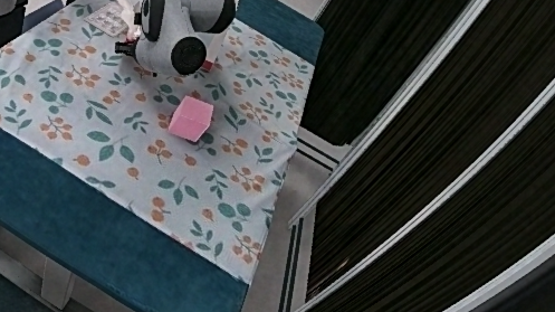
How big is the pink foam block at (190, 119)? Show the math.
Actual span ≈ 8.9 cm
Edge pixels: (184, 138), (198, 100)
Apparent span = √((198 - 184)² + (138 - 100)²) = 40 px
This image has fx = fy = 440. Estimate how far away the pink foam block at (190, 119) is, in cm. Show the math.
Distance from the camera = focal length × actual span / apparent span = 440 × 8.9 / 40 = 97.9 cm
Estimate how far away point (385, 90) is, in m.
1.913
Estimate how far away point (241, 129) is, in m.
1.054
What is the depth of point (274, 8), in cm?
165.6
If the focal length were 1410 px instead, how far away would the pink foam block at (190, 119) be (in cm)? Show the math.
Distance from the camera = focal length × actual span / apparent span = 1410 × 8.9 / 40 = 313.7 cm
